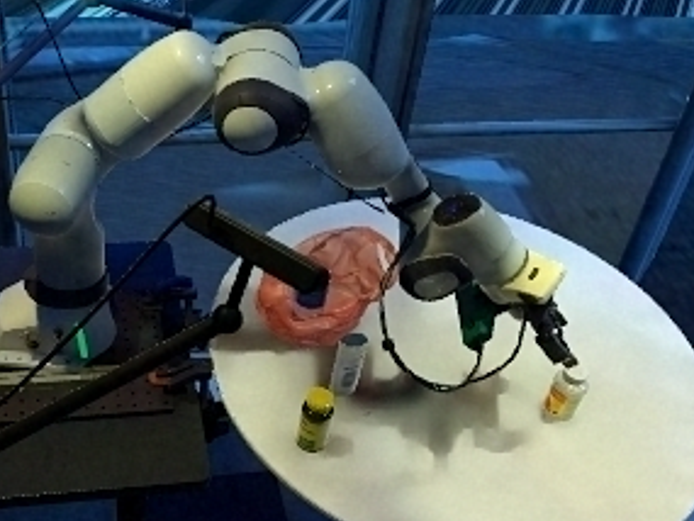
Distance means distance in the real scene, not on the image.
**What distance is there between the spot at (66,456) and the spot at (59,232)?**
0.36 metres

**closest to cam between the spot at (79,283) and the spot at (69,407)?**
The spot at (69,407)

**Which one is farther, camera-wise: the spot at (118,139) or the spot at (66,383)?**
The spot at (66,383)

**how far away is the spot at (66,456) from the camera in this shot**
1.45 metres

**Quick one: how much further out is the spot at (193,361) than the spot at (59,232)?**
0.24 metres

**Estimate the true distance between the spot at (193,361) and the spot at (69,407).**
0.53 metres

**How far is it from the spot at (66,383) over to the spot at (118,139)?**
0.45 metres

